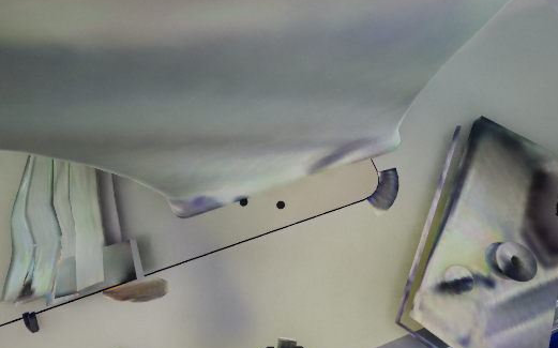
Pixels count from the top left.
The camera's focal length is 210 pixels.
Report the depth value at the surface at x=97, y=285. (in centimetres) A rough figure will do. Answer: 12
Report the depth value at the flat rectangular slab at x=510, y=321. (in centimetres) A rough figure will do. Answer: 10
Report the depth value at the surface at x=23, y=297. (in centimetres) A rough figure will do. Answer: 13
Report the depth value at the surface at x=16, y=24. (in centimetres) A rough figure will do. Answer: 4
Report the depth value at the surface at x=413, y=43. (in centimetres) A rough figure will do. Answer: 7
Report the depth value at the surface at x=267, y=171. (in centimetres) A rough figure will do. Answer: 14
